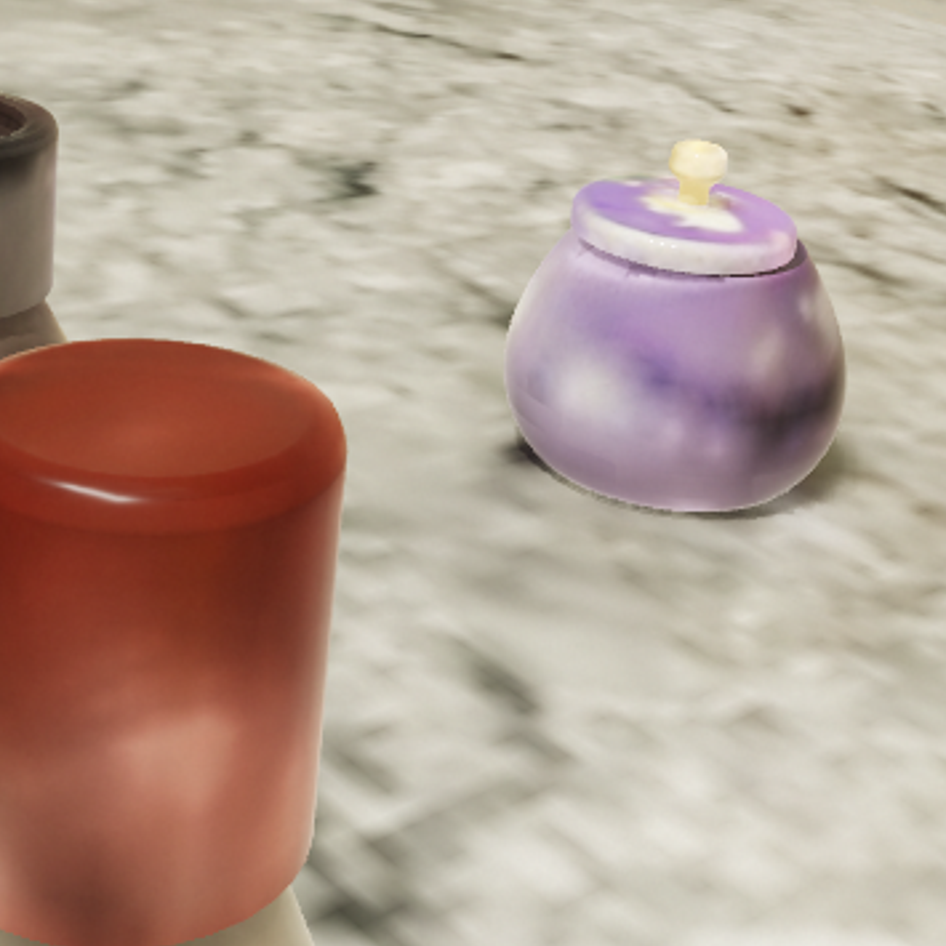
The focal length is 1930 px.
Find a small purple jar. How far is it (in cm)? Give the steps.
Pixel: (704, 395)
Endpoints: (503, 363), (847, 379)
Size in pixels = sqrt((847 - 503)**2 + (379 - 363)**2) = 344 px
Physical size ~ 9.1 cm
Distance from the camera = focal length * physical size / size in pixels = 1930 * 9.1 / 344 = 51.1 cm
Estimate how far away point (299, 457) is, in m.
0.167
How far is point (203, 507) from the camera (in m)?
0.159
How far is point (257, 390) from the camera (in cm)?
17.9
